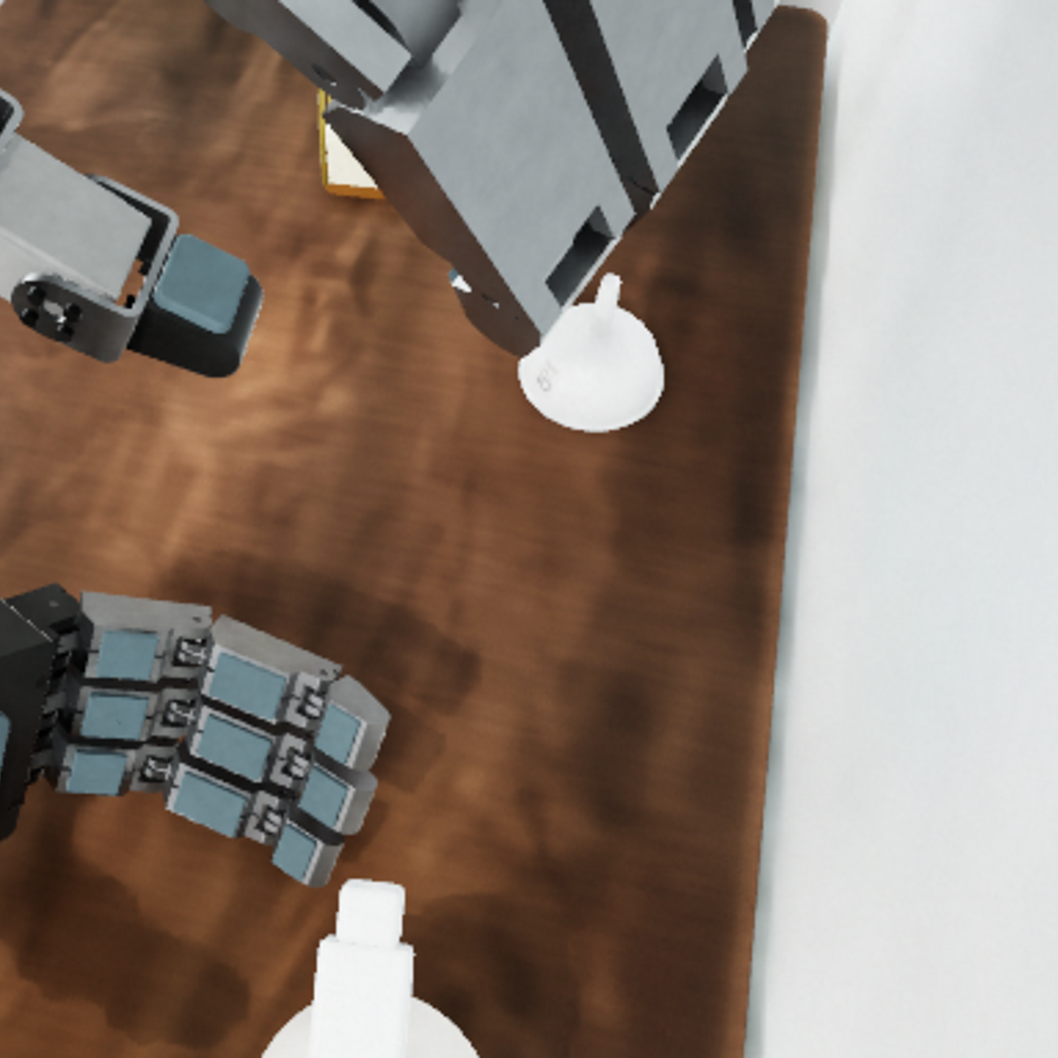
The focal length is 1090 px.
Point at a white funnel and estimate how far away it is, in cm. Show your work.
Position in the image: (599, 365)
Endpoints: (549, 418), (642, 325)
Span in pixels = √((642 − 549)² + (418 − 325)²) = 132 px
Physical span ≈ 7.3 cm
Depth = focal length × physical span ÷ span in pixels = 1090 × 7.3 ÷ 132 = 60.3 cm
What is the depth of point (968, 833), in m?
0.315
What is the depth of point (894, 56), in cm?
61.7
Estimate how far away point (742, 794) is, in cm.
51.5
